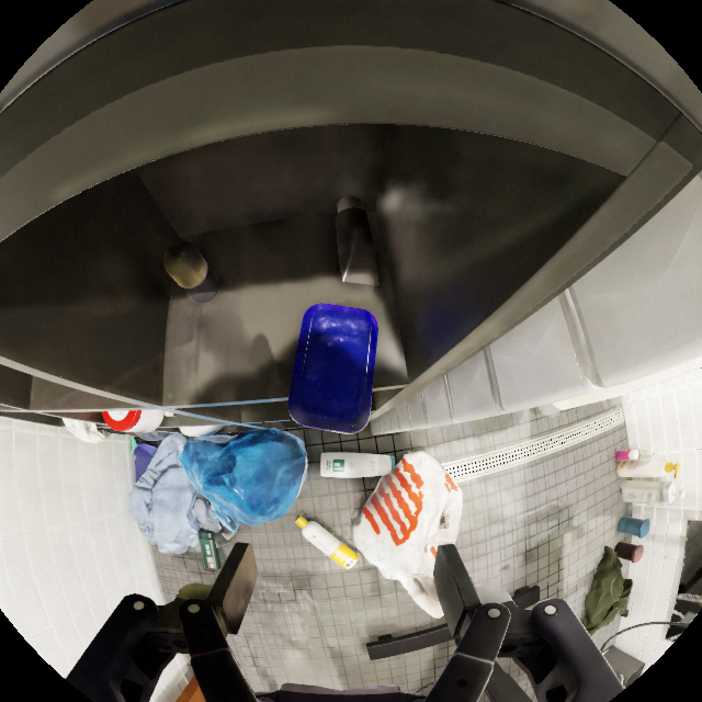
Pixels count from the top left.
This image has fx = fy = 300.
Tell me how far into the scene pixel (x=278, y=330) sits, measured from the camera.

about 27.1 cm

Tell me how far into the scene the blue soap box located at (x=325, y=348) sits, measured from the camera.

about 23.5 cm

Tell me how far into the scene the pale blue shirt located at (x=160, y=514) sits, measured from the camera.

about 62.7 cm

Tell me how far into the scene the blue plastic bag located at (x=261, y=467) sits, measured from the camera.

about 61.8 cm

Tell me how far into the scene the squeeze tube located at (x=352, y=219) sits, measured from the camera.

about 27.8 cm

